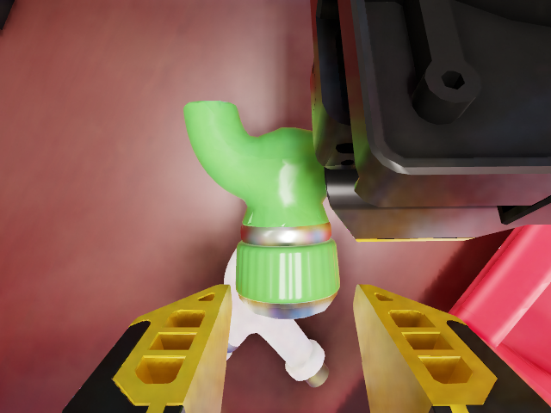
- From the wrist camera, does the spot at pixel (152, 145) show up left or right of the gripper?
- Left
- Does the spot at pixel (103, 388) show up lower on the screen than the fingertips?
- Yes
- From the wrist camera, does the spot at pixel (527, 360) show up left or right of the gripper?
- Right
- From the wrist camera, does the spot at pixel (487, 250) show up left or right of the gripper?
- Right
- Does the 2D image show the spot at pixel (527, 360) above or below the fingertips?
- Below
